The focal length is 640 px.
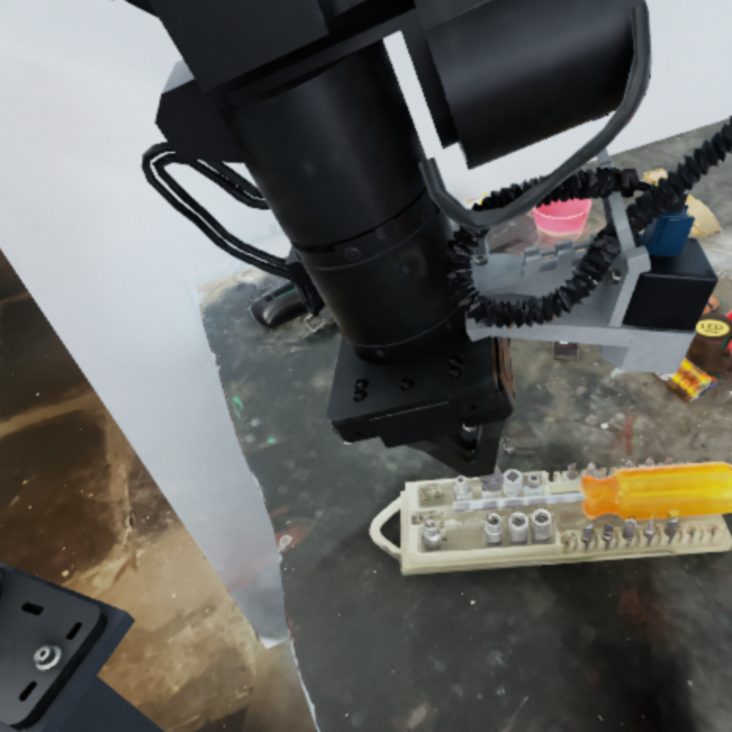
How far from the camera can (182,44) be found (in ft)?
0.529

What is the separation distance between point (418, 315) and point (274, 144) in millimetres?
75

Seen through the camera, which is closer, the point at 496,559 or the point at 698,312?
the point at 698,312

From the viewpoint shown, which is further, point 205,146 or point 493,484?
point 493,484

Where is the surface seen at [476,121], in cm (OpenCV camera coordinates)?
(3.3, -7.2, 18.7)

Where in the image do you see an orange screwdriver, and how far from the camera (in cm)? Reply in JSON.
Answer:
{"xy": [632, 488], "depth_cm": 35.0}

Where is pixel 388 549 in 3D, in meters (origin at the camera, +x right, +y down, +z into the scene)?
(0.014, 0.112, 0.383)

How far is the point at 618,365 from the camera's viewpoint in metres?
0.247

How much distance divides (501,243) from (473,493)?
0.316 meters

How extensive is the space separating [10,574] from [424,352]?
12.84 inches

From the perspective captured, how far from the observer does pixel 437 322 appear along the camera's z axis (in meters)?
0.234

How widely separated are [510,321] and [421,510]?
0.202m

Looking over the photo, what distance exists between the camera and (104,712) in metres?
0.506

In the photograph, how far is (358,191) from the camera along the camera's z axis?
200 millimetres

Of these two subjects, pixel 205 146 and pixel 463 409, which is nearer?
pixel 205 146

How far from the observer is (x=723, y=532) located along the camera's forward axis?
342 mm

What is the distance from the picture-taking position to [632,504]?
34.9 centimetres

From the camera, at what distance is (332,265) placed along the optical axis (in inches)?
8.60
